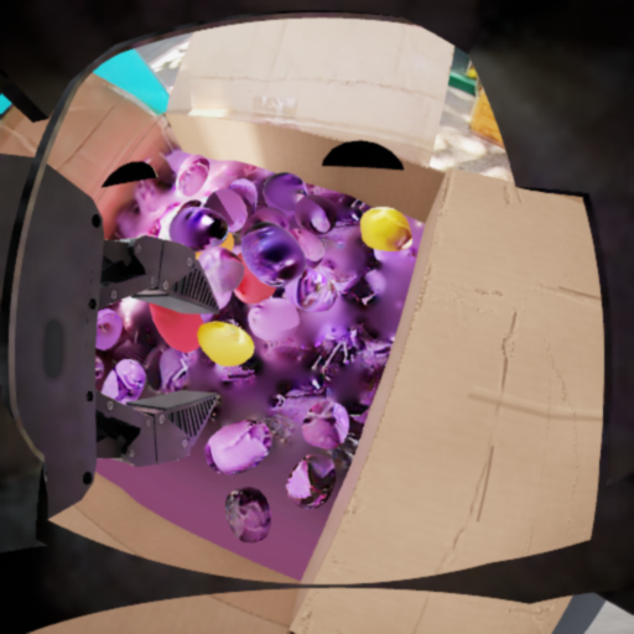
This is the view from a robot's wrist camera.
which is nearer, the point at [443, 426] or the point at [452, 274]
Format: JSON -> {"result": "point at [443, 426]"}
Need depth of the point at [360, 300] from the camera. Use cm. Format: JSON -> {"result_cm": 26.1}
Give the depth of the point at [432, 121] relative to the camera. Use cm. Format: JSON -> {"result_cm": 20.8}
What's the depth of the point at [232, 193] in this frame? Use cm. Format: JSON -> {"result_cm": 24.0}
In this image, which is closer: the point at [330, 217] or the point at [322, 609]? Format: JSON -> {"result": "point at [322, 609]"}
I want to know how far the point at [360, 300] is from the point at [452, 274]. Use cm. Format: JSON -> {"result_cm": 9.1}
Now find how far the point at [322, 609] is from the point at [443, 426]. Use cm. Format: JSON -> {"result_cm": 13.7}
